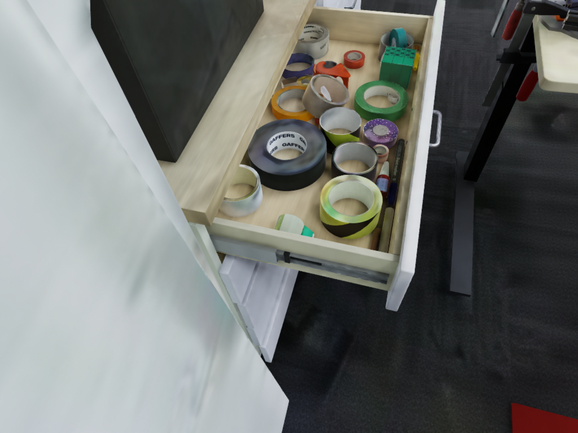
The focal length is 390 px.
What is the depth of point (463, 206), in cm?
148.1
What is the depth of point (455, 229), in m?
1.426
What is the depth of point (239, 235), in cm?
63.6
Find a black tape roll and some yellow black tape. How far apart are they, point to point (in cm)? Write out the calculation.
Black tape roll: pixel (289, 178), depth ~ 72.9 cm
Yellow black tape: pixel (367, 196), depth ~ 70.8 cm
Difference across the image ~ 14.5 cm
Depth difference = 72.9 - 70.8 = 2.1 cm
Straight-line distance = sqrt(difference across the image**2 + depth difference**2) = sqrt(14.5**2 + 2.1**2) = 14.7 cm
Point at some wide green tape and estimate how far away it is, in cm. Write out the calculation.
Pixel: (392, 91)
Edge pixels: (354, 100), (407, 101)
Size in the image = sqrt((407 - 354)**2 + (101 - 100)**2) = 53 px
Physical size ~ 11.6 cm
Depth = focal length * physical size / size in the image = 390 * 11.6 / 53 = 85.4 cm
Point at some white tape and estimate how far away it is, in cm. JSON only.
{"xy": [252, 204], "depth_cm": 71.6}
